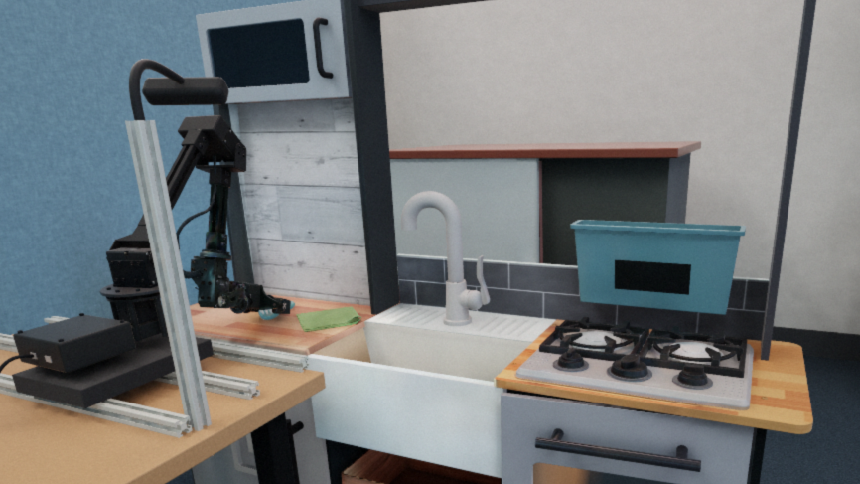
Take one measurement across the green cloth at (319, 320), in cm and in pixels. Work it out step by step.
True size: about 10.6 cm
Edges: (299, 323), (358, 315)
Apparent size = sqrt((358 - 299)^2 + (323 - 315)^2) = 60 px
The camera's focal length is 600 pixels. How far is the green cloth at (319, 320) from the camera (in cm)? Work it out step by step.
Depth = focal length * true size / apparent size = 600 * 10.6 / 60 = 106.0 cm
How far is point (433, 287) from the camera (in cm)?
118.9
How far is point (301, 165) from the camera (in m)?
1.182
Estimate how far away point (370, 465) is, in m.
1.161
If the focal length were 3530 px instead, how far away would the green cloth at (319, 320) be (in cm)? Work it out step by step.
Depth = focal length * true size / apparent size = 3530 * 10.6 / 60 = 623.6 cm
